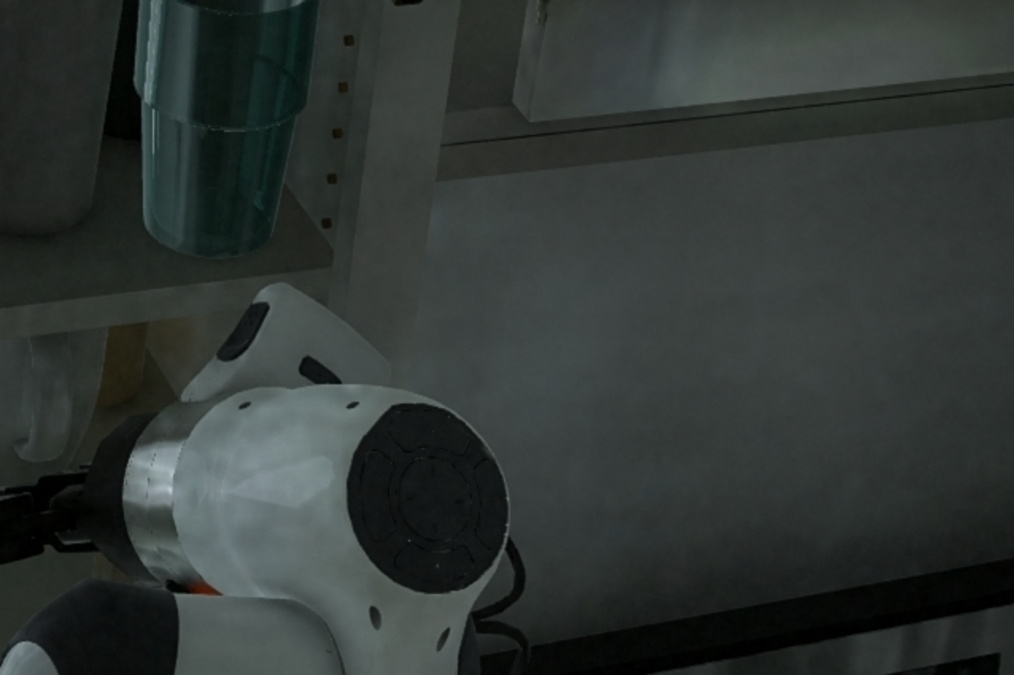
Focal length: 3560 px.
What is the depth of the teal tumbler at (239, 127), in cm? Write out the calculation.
Physical span ≈ 7.3 cm
Endpoints: (141, 120), (293, 131)
Span in pixels = √((293 - 141)² + (131 - 120)²) = 152 px
Distance = focal length · physical span / span in pixels = 3560 · 7.3 / 152 = 171.0 cm
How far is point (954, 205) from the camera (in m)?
2.278
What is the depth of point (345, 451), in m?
1.295
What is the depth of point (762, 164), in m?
2.191
